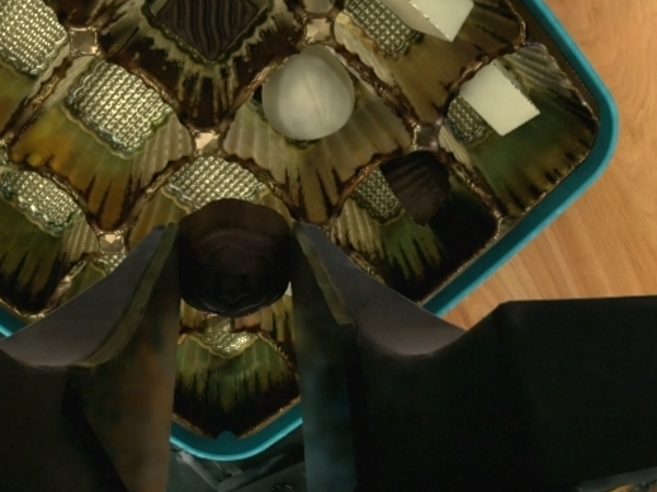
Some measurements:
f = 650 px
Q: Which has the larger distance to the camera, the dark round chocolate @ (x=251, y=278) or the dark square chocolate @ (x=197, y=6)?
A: Measured from the camera, the farther of the dark round chocolate @ (x=251, y=278) and the dark square chocolate @ (x=197, y=6) is the dark square chocolate.
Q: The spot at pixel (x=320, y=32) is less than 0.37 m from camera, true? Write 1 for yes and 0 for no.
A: 1
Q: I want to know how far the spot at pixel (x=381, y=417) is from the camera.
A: The distance between the camera and the spot at pixel (x=381, y=417) comes out to 0.075 m.
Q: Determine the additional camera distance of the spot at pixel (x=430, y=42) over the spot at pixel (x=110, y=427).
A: The extra depth of the spot at pixel (x=430, y=42) over the spot at pixel (x=110, y=427) is 0.133 m.
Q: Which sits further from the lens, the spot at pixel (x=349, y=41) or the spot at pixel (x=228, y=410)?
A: Checking the spot at pixel (x=228, y=410) against the spot at pixel (x=349, y=41), the farther from the camera turns out to be the spot at pixel (x=228, y=410).
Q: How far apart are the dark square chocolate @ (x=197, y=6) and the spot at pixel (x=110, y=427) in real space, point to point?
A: The distance from the dark square chocolate @ (x=197, y=6) to the spot at pixel (x=110, y=427) is 0.144 m.
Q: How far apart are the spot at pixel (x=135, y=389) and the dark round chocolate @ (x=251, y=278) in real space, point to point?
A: Going straight from the spot at pixel (x=135, y=389) to the dark round chocolate @ (x=251, y=278) covers 0.055 m.
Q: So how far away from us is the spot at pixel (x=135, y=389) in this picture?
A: The range from the camera to the spot at pixel (x=135, y=389) is 0.087 m.
